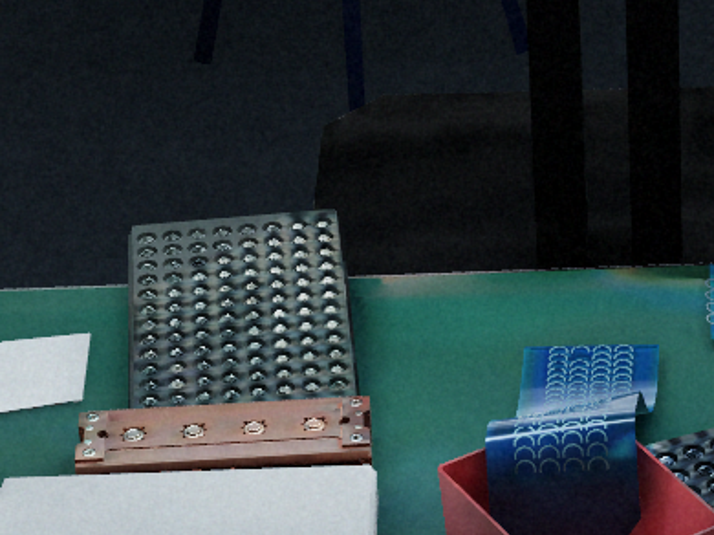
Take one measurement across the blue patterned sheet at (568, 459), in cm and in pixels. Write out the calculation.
Actual size ≈ 9.6 cm
Endpoints: (485, 448), (636, 468)
Apparent size = √((636 - 485)² + (468 - 448)²) = 152 px
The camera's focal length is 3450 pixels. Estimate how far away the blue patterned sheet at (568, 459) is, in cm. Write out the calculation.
Distance = focal length × actual size / apparent size = 3450 × 9.6 / 152 = 217.9 cm
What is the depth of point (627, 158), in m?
3.60
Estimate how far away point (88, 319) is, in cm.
246.1
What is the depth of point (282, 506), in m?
2.23
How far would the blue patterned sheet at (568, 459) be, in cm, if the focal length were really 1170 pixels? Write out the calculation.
Distance = focal length × actual size / apparent size = 1170 × 9.6 / 152 = 73.9 cm
